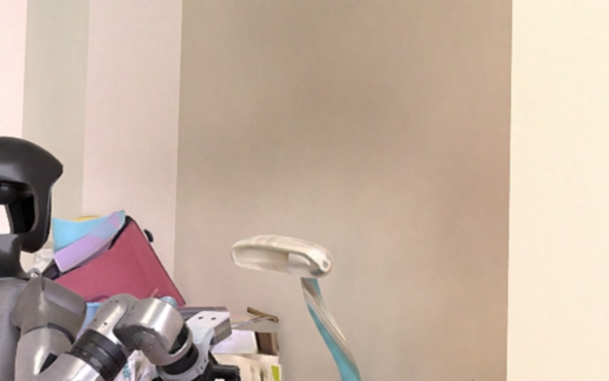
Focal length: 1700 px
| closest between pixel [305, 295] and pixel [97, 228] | pixel [305, 295] |
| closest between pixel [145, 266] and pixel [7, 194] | pixel [7, 194] |
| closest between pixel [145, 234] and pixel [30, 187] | pixel [30, 187] |
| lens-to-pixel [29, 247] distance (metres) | 2.23 |
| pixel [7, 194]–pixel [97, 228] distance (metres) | 0.73 |
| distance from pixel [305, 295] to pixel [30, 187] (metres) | 0.46 |
